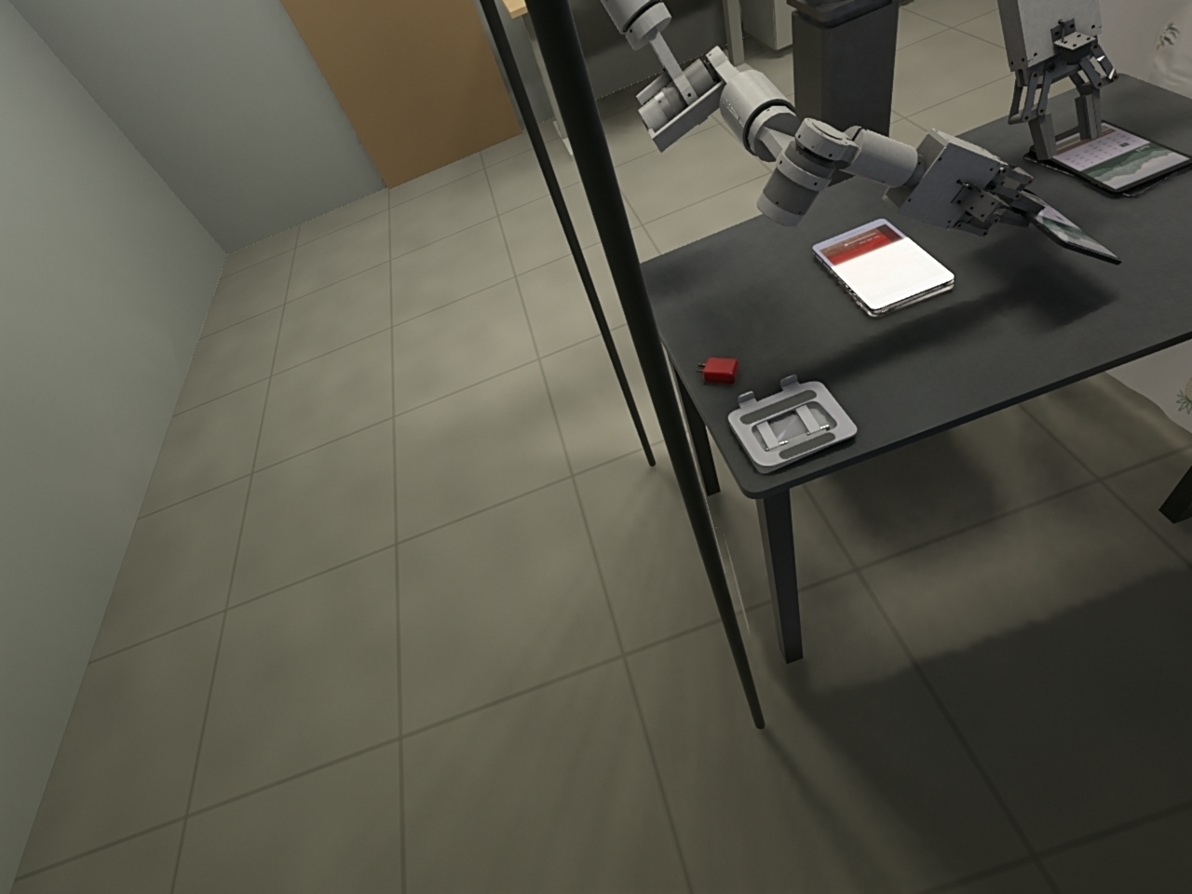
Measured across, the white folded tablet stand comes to 6 inches.
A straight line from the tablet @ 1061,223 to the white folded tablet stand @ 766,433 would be 19 inches long.
